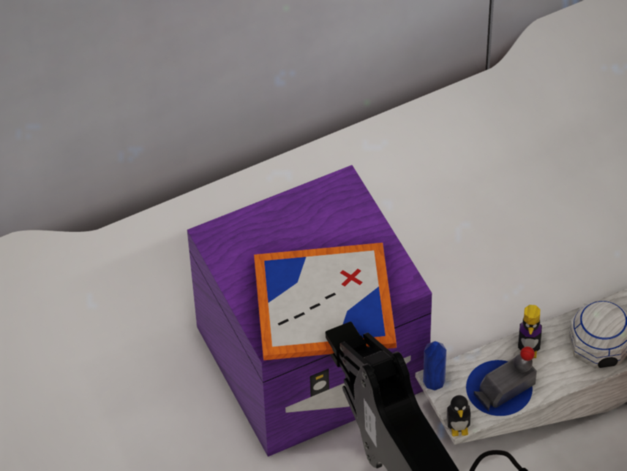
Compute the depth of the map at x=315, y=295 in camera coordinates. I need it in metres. 1.49 m.
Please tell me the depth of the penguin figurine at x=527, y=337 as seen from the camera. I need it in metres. 1.55 m.
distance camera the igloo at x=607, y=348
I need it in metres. 1.54 m.
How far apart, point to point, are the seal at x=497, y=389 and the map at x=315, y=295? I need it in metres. 0.14 m.
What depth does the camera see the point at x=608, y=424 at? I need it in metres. 1.58 m.
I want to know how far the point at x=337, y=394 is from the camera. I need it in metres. 1.55 m.
